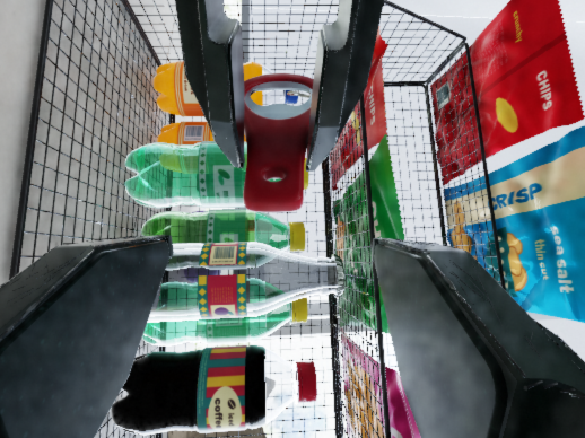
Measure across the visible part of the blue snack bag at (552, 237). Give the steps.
Real size ~ 14.1 cm
Edges: (534, 151), (571, 320)
Apparent size = sqrt((571 - 534)**2 + (320 - 151)**2) = 173 px
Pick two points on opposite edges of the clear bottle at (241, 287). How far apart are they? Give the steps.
Real size ~ 5.0 cm
Edges: (239, 241), (243, 317)
Apparent size = sqrt((243 - 239)**2 + (317 - 241)**2) = 76 px
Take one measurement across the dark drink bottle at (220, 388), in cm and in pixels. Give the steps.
Real size ~ 13.7 cm
Edges: (126, 394), (298, 384)
Apparent size = sqrt((298 - 126)**2 + (394 - 384)**2) = 172 px
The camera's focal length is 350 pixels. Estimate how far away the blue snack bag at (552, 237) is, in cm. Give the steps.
Distance = focal length * real size / apparent size = 350 * 14.1 / 173 = 28.5 cm
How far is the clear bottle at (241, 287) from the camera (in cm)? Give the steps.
Distance = focal length * real size / apparent size = 350 * 5.0 / 76 = 23.0 cm
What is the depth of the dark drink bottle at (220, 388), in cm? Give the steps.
Distance = focal length * real size / apparent size = 350 * 13.7 / 172 = 27.9 cm
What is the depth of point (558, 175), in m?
0.288
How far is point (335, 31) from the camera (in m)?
0.116
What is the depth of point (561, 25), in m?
0.288
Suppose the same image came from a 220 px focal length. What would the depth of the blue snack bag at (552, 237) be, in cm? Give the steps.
Distance = focal length * real size / apparent size = 220 * 14.1 / 173 = 17.9 cm
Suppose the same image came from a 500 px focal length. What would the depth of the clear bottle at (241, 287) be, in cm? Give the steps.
Distance = focal length * real size / apparent size = 500 * 5.0 / 76 = 32.9 cm
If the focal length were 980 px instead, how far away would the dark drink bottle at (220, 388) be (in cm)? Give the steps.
Distance = focal length * real size / apparent size = 980 * 13.7 / 172 = 78.1 cm
